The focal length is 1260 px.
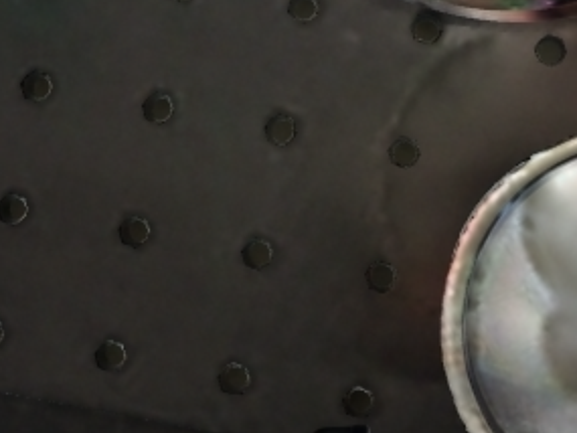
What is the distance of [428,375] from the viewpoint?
0.252 m

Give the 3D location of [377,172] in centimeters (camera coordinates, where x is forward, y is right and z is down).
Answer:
(25.2, 1.8, -0.9)

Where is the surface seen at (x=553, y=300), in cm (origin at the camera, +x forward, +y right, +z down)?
(20.0, 4.2, 1.4)

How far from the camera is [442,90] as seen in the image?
250 mm

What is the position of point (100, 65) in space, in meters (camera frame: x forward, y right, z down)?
(0.260, -0.038, -0.031)

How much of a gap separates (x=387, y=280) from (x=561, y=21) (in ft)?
0.208

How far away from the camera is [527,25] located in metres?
0.248

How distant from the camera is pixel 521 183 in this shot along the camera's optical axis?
0.194m

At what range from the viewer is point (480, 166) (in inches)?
9.83

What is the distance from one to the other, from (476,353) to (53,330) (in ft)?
0.321

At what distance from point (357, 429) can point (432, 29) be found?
0.123 m

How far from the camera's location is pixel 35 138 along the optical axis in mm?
262

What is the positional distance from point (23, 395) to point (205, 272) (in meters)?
0.044

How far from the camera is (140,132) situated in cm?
25.9

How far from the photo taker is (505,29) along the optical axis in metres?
0.248

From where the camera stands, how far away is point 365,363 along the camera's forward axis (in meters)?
0.253
